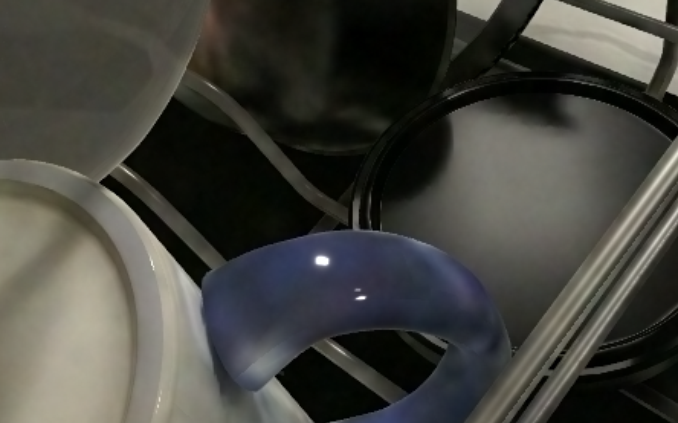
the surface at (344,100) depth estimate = 22.6 cm
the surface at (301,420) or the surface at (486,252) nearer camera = The surface at (301,420)
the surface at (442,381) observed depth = 17.1 cm
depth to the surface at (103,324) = 12.0 cm
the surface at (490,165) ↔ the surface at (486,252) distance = 2.5 cm
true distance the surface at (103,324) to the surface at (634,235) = 7.6 cm
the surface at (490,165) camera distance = 21.0 cm
